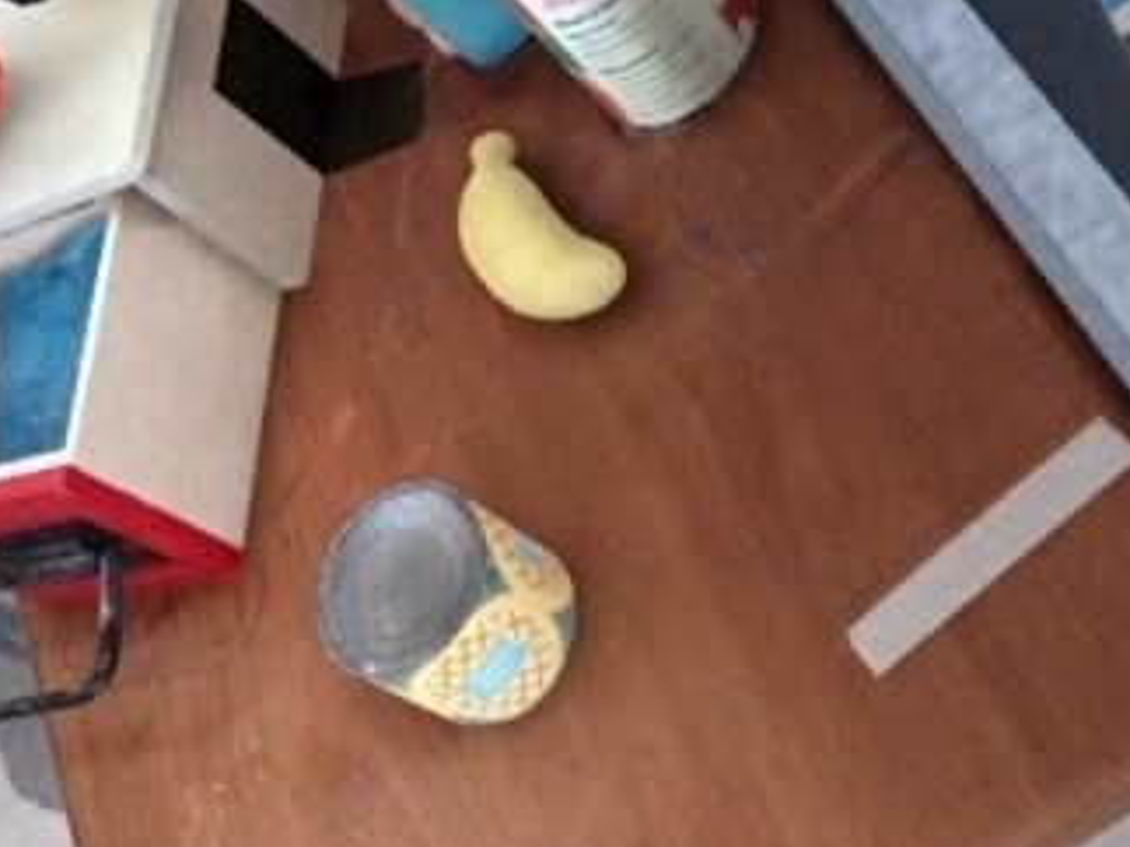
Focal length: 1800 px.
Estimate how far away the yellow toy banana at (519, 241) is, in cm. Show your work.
True size: about 3.4 cm
Endpoints: (479, 279), (552, 212)
Size in the image = sqrt((552 - 479)^2 + (279 - 212)^2) = 99 px
Depth = focal length * true size / size in the image = 1800 * 3.4 / 99 = 61.8 cm
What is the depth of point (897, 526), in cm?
52.2
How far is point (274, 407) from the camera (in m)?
0.70
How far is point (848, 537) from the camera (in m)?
0.53
